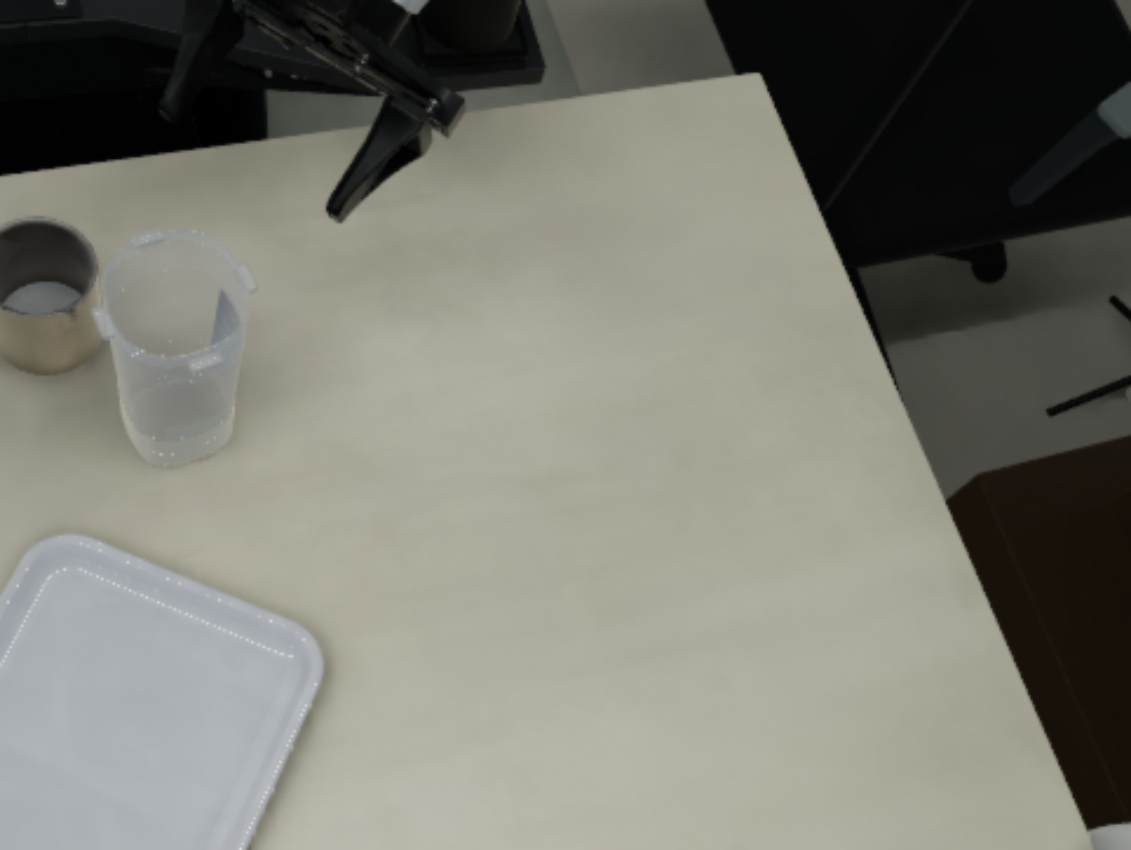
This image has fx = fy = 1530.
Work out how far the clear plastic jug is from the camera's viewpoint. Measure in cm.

92.4 centimetres

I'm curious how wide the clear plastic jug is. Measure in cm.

8.1 centimetres

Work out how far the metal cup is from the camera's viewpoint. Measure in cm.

98.6 centimetres

